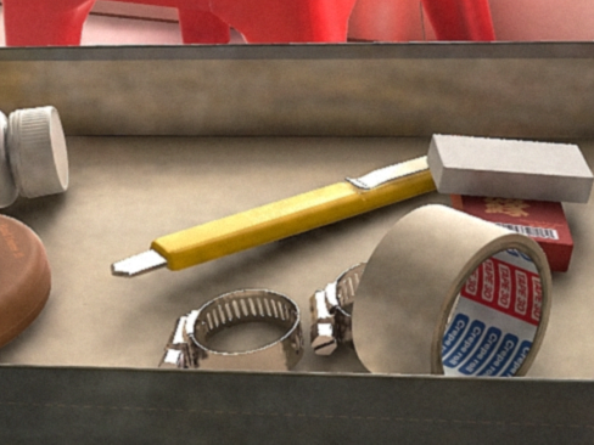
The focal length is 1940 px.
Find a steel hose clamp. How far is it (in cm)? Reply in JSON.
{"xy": [194, 355], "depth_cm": 59.1}
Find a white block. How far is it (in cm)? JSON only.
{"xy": [493, 172], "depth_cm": 62.8}
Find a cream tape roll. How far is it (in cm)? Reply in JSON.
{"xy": [517, 279], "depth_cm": 56.3}
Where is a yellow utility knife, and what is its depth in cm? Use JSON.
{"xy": [364, 193], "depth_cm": 65.9}
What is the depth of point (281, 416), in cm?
53.1
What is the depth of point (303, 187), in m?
0.688
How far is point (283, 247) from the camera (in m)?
0.651
